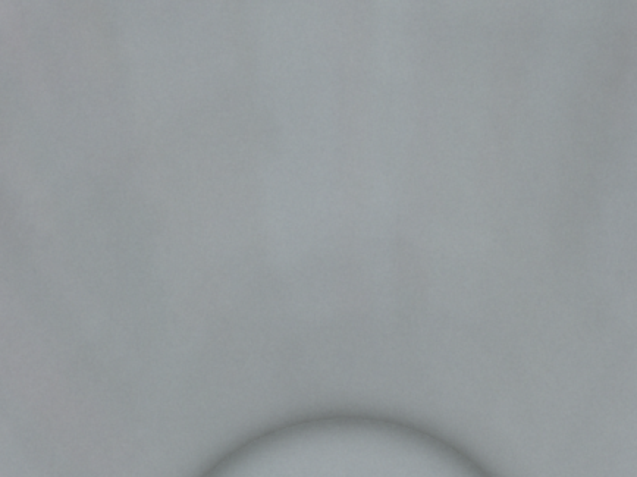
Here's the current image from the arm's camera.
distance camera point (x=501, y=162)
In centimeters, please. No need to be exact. Somewhere near 12 cm.
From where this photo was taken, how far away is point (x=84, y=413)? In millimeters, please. Its depth is about 131 mm.
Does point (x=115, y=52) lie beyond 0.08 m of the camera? yes
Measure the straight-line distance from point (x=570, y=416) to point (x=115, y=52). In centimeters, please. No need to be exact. Roughly 8 cm in a straight line.
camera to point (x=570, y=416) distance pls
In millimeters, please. The camera is 135 mm from point (x=570, y=416).
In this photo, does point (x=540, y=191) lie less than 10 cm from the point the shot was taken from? no
